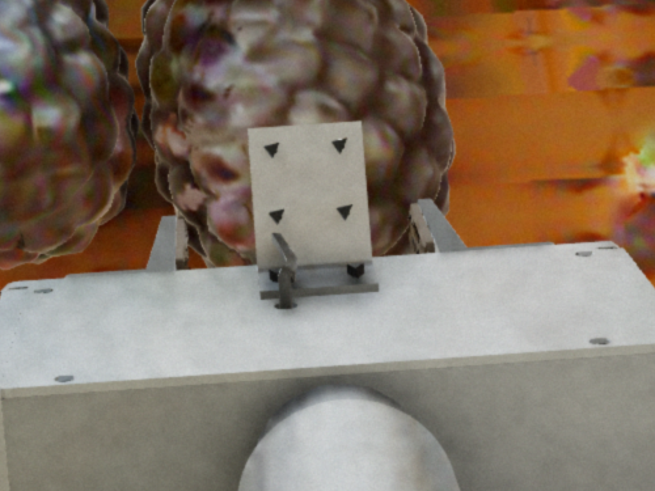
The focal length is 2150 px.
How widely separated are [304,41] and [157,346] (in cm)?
19.5

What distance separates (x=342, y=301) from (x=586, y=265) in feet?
0.197

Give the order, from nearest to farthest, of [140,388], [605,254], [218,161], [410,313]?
[140,388] < [410,313] < [605,254] < [218,161]

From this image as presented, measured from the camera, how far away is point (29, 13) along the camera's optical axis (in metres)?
0.636

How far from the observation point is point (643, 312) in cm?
46.2

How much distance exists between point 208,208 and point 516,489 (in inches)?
8.46

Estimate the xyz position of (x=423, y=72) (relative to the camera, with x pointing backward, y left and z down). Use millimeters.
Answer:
(-653, -29, -52)

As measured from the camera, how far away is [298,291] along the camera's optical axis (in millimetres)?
487

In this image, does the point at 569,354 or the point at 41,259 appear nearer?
the point at 569,354

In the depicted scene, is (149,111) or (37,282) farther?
(149,111)

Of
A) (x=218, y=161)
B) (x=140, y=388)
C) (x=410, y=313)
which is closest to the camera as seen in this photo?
(x=140, y=388)

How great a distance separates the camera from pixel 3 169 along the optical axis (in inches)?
24.72

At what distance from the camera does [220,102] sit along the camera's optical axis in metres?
0.632

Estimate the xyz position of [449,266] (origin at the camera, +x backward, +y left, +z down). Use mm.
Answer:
(-506, -29, 5)

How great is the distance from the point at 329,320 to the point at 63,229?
193mm

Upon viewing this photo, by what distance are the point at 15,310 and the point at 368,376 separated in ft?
0.312

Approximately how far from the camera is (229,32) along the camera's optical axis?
63.3cm

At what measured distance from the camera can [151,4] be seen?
0.656 m

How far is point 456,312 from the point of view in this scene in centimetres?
47.0

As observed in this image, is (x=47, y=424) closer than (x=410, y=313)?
Yes

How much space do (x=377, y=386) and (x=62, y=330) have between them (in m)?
0.077

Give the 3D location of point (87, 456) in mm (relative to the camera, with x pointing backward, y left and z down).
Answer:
(-439, 49, 43)

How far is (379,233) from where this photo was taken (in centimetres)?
63.7
